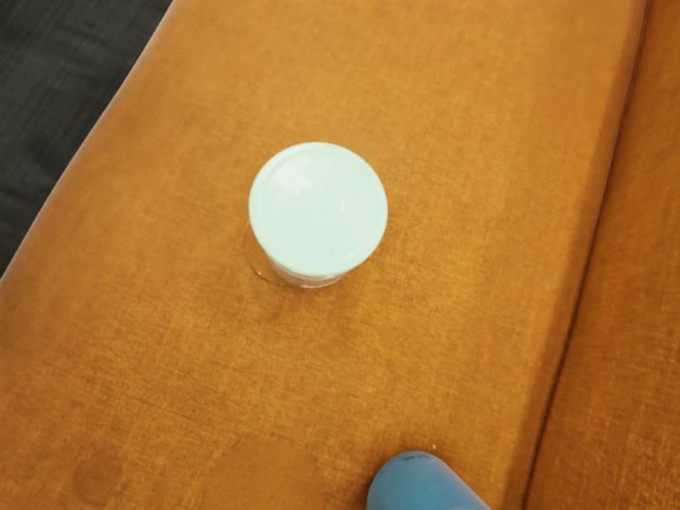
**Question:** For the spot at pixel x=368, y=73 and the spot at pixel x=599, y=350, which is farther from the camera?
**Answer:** The spot at pixel x=368, y=73, by depth.

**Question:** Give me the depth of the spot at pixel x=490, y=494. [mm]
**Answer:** Somewhere near 282 mm.

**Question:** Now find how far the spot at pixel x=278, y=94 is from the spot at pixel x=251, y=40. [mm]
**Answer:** About 71 mm apart.

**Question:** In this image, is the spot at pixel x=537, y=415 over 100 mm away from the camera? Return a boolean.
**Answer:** true

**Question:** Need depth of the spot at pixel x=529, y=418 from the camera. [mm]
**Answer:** Approximately 299 mm.

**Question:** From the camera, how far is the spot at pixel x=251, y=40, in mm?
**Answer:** About 332 mm.

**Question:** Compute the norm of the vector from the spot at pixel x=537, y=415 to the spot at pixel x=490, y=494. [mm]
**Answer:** It's about 83 mm.

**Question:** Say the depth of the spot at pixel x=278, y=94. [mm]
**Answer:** Somewhere near 320 mm.

